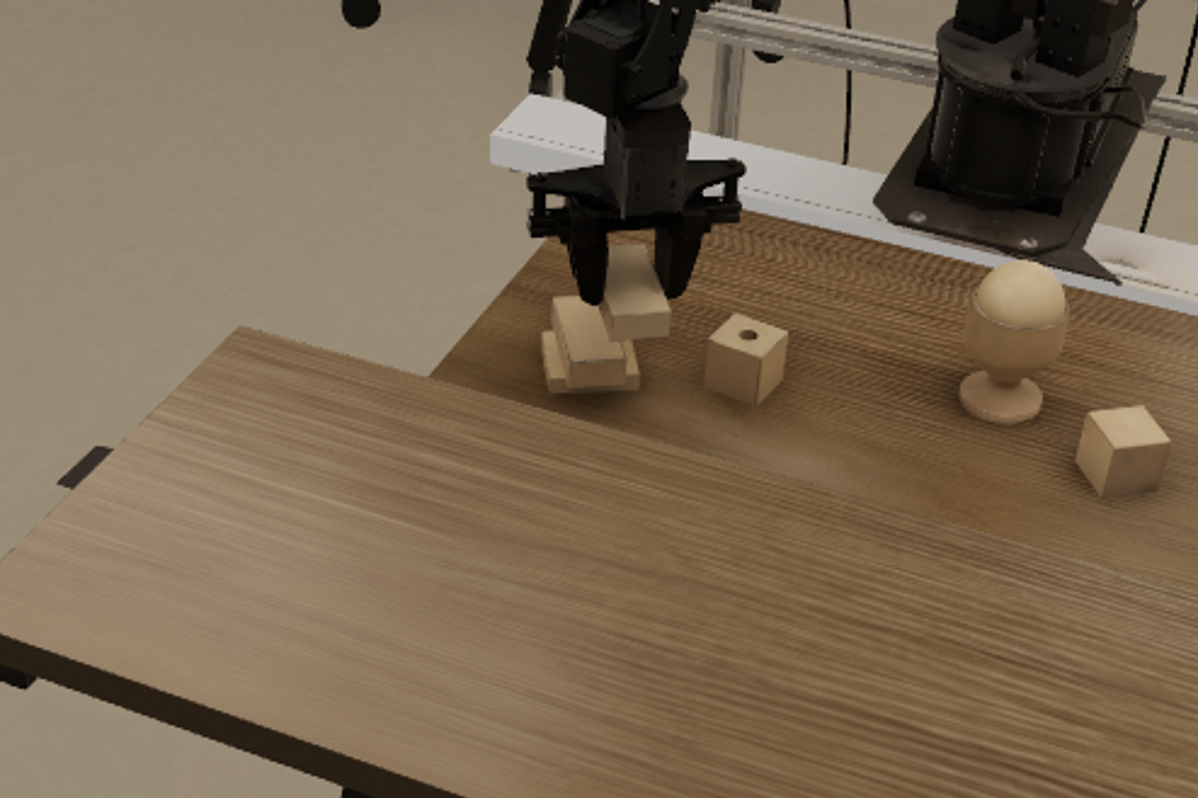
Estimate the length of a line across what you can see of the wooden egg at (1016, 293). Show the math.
Real size ≈ 4.0 cm
Edge pixels: (977, 293), (1064, 293)
Size in pixels = 1064 − 977 = 87 px
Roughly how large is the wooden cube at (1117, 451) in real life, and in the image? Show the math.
Real size ≈ 4.5 cm
Edge pixels: (1077, 457), (1170, 445)
Size in pixels = √((1170 − 1077)² + (457 − 445)²) = 94 px
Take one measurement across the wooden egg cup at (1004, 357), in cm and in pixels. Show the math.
Real size ≈ 3.9 cm
Edge pixels: (967, 351), (1049, 365)
Size in pixels = √((1049 − 967)² + (365 − 351)²) = 83 px
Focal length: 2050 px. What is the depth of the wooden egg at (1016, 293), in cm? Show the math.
Distance = focal length × real size ÷ size in pixels = 2050 × 4.0 ÷ 87 = 94.3 cm
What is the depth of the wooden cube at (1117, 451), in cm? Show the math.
Distance = focal length × real size ÷ size in pixels = 2050 × 4.5 ÷ 94 = 98.1 cm
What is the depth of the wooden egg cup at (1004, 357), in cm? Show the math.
Distance = focal length × real size ÷ size in pixels = 2050 × 3.9 ÷ 83 = 96.3 cm
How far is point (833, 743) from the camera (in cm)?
66.0
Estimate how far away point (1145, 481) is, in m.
0.971
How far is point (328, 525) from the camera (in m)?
0.744
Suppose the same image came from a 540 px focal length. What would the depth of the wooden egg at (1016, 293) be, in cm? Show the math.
Distance = focal length × real size ÷ size in pixels = 540 × 4.0 ÷ 87 = 24.8 cm
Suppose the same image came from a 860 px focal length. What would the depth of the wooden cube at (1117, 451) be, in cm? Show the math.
Distance = focal length × real size ÷ size in pixels = 860 × 4.5 ÷ 94 = 41.2 cm
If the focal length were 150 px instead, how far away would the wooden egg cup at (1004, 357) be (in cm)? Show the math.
Distance = focal length × real size ÷ size in pixels = 150 × 3.9 ÷ 83 = 7.0 cm
